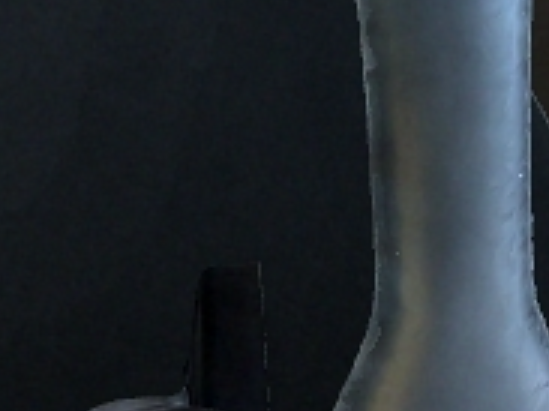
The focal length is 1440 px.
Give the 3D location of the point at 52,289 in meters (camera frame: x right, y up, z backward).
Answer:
(-0.044, -0.017, -0.290)

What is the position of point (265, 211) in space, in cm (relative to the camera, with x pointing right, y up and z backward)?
(-0.2, -0.1, -28.5)

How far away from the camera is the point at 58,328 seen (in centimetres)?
29.4

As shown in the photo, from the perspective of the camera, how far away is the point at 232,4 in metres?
0.270

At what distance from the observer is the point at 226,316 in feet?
0.485

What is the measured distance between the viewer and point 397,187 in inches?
7.55

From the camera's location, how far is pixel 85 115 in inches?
10.91

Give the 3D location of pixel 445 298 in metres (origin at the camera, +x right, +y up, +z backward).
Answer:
(0.024, -0.013, -0.204)

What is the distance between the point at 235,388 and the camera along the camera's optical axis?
0.134 metres

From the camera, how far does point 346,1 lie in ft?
0.885

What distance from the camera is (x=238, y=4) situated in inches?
10.62

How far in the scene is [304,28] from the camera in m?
0.271
